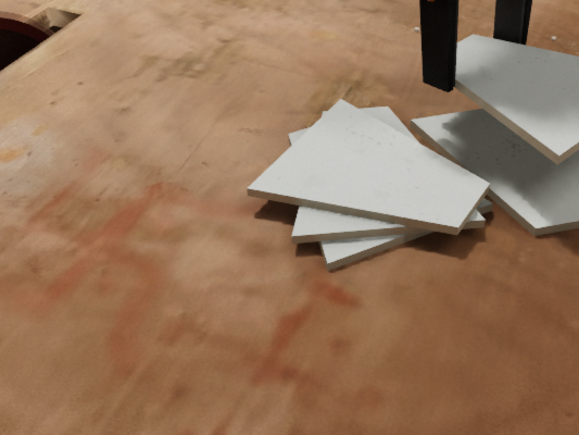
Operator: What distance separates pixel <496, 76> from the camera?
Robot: Roughly 0.477 meters.
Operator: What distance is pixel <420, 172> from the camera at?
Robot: I'd estimate 0.466 meters.
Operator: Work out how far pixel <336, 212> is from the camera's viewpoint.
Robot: I'd say 0.451 meters.
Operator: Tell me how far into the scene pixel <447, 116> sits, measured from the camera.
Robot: I'd say 0.529 meters.
